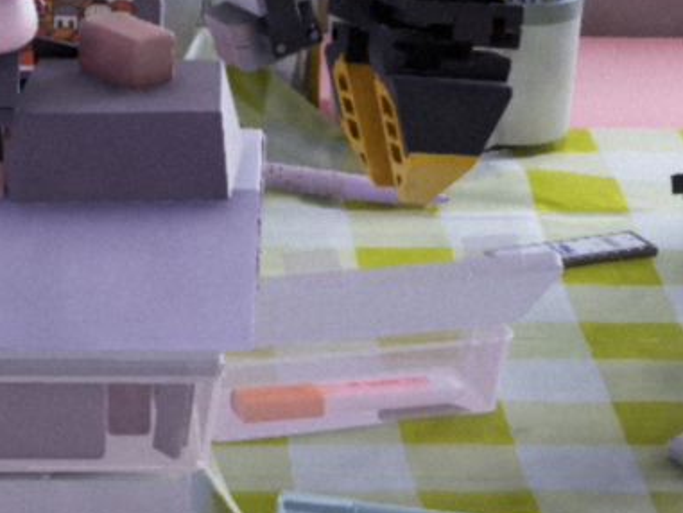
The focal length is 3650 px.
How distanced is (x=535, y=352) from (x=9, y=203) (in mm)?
506

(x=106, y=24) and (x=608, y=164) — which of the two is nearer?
(x=106, y=24)

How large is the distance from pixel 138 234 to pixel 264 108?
0.712 meters

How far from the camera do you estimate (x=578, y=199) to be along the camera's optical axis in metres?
2.083

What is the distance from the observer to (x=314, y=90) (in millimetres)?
2192

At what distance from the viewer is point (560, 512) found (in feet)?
5.506

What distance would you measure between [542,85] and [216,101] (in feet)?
2.476

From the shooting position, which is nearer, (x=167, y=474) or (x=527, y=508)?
(x=167, y=474)

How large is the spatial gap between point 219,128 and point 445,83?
0.259 metres

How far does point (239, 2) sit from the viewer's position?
1644mm

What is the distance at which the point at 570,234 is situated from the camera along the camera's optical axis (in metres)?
2.040

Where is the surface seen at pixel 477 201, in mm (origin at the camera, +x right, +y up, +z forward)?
(78, 31, 2079)

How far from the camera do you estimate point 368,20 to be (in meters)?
1.652

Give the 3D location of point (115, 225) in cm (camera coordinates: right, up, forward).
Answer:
(-8.9, 1.2, 143.1)

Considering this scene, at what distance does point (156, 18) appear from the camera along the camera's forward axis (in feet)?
6.531

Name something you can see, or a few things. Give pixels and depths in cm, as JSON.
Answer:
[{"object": "grey box", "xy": [56, 131], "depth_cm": 139.7}, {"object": "storage box", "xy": [22, 424], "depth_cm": 144.8}]

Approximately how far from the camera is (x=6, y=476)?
145.2 cm

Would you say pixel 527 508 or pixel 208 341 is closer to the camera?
pixel 208 341
